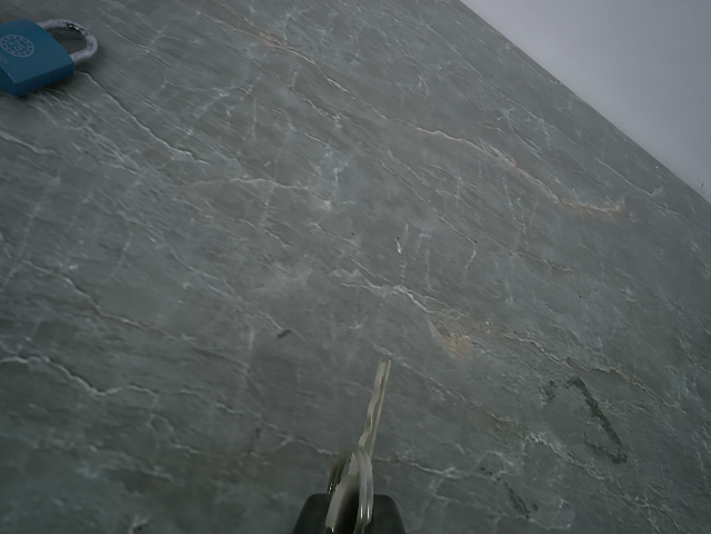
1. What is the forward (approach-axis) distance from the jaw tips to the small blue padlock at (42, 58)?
13.3 cm
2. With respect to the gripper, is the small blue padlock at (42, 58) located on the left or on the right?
left
